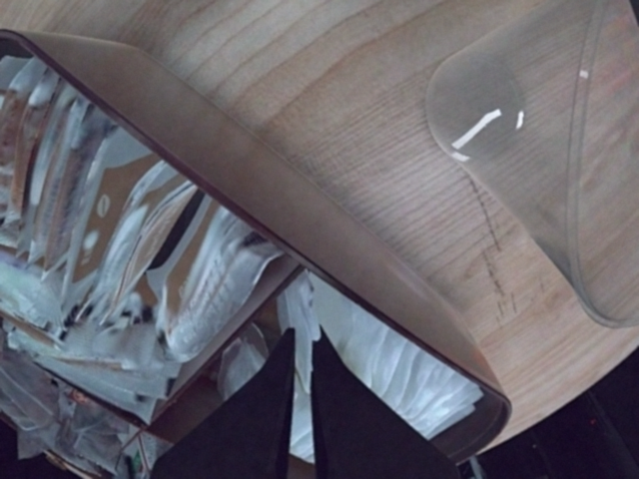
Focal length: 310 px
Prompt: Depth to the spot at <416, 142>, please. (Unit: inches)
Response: Approximately 4.5 in

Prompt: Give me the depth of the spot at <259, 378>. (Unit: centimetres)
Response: Approximately 7.1 cm

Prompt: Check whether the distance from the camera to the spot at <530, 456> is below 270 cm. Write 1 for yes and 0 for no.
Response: 1

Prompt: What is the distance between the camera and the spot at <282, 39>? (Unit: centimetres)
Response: Approximately 9.5 cm

